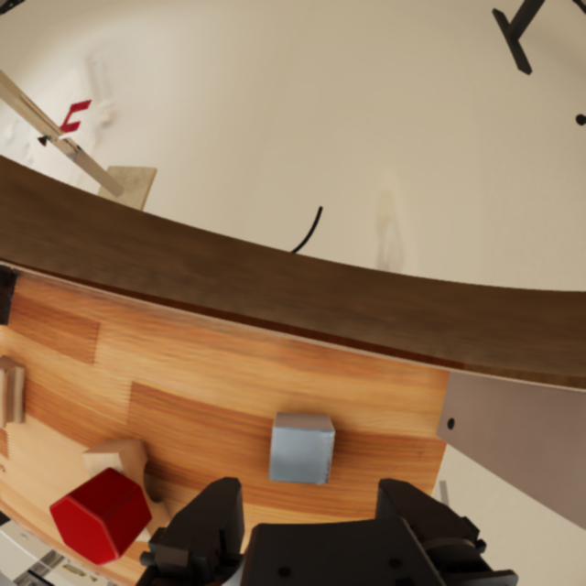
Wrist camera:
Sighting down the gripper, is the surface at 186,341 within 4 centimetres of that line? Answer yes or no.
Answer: no
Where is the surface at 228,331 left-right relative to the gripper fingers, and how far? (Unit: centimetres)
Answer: Roughly 4.3 centimetres left.
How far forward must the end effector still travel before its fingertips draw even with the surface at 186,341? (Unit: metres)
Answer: Something like 0.058 metres.
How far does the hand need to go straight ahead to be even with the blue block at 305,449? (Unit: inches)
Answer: 1.1 inches more.
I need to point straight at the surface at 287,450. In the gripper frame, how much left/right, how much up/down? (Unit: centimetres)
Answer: The gripper should go 1.0 centimetres left and 1.4 centimetres up.
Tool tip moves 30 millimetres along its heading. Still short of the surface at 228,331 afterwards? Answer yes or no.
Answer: yes
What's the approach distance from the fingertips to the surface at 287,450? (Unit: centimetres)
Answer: About 2.7 centimetres.
